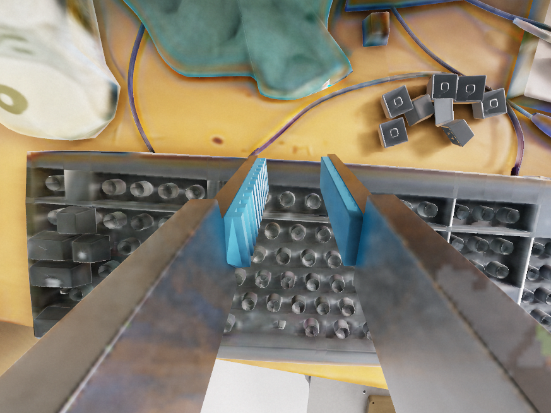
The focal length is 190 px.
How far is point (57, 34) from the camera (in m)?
0.110
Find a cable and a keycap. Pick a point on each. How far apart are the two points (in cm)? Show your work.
Cable: pixel (363, 84), depth ≈ 14.2 cm
Keycap: pixel (375, 35), depth ≈ 13.4 cm
Difference in the image plane ≈ 3.0 cm
Depth difference = 14.2 − 13.4 = 0.8 cm
Distance = √(difference in the image plane² + depth difference²) = √(3.0² + 0.8²) = 3.1 cm
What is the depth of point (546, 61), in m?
0.135
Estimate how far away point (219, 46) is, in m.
0.131
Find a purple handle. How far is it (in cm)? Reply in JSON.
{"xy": [540, 120], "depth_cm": 14.5}
